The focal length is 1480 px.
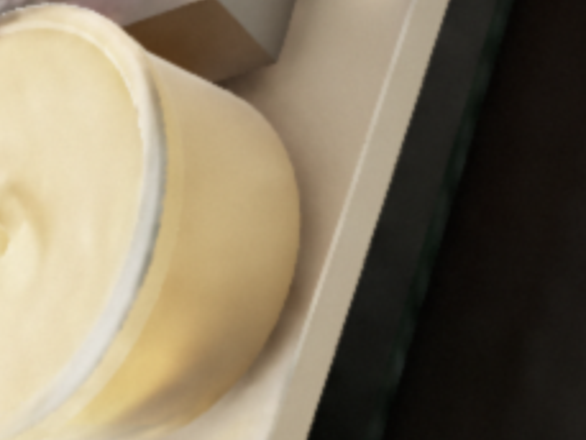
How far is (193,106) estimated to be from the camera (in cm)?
32.6

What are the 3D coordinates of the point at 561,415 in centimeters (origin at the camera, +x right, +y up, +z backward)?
(8.7, -6.4, -50.9)

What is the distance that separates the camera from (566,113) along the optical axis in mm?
549

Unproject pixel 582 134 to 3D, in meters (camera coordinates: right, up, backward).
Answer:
(0.101, 0.031, -0.543)

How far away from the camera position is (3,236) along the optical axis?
0.314 metres

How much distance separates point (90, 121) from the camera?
1.032ft

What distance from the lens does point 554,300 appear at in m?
0.525

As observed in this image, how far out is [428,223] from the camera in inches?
21.90

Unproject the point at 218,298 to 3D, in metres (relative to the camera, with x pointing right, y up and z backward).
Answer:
(-0.016, -0.017, -0.321)

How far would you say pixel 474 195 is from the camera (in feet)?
1.824

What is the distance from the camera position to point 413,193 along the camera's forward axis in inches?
22.22

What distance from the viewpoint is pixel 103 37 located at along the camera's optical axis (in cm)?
32.0
